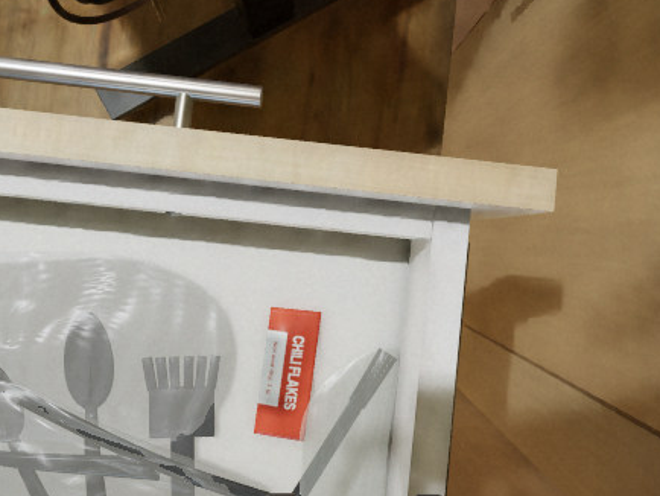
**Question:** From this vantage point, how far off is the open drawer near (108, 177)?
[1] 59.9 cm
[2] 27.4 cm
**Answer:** [2] 27.4 cm

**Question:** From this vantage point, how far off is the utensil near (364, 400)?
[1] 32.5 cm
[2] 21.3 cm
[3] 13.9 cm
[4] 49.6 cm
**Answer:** [1] 32.5 cm

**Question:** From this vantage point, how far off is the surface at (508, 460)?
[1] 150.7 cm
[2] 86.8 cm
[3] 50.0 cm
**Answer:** [3] 50.0 cm

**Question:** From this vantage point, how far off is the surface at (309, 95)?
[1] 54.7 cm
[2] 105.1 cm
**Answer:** [2] 105.1 cm

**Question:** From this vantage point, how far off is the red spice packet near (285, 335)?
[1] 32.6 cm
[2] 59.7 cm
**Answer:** [1] 32.6 cm

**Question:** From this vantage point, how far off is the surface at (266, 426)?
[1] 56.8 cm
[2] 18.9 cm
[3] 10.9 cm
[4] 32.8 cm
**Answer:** [4] 32.8 cm

